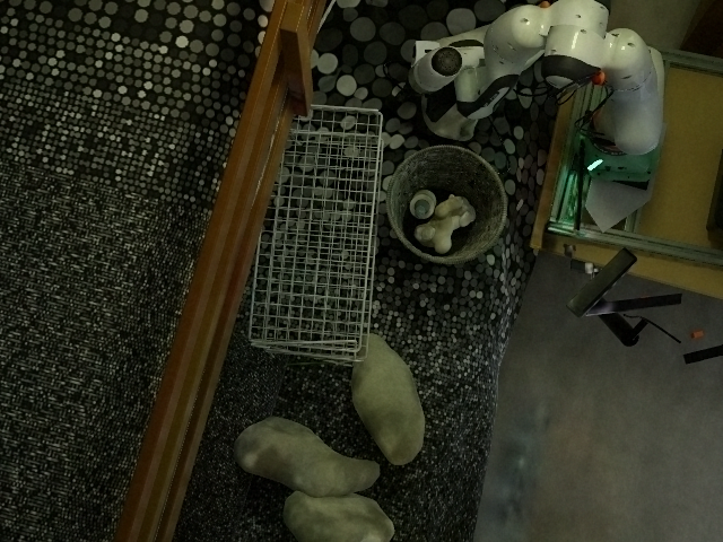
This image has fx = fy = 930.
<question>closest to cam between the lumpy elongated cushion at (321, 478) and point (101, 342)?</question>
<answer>point (101, 342)</answer>
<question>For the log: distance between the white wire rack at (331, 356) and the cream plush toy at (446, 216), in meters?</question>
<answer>0.46 metres</answer>
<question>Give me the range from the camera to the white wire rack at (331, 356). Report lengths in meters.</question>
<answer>2.22 metres</answer>
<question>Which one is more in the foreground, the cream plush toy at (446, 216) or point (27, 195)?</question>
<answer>point (27, 195)</answer>
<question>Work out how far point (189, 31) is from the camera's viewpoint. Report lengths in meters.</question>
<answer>1.58 metres</answer>
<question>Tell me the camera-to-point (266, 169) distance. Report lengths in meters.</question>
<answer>1.70 metres</answer>
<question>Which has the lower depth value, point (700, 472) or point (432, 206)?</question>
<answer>point (432, 206)</answer>
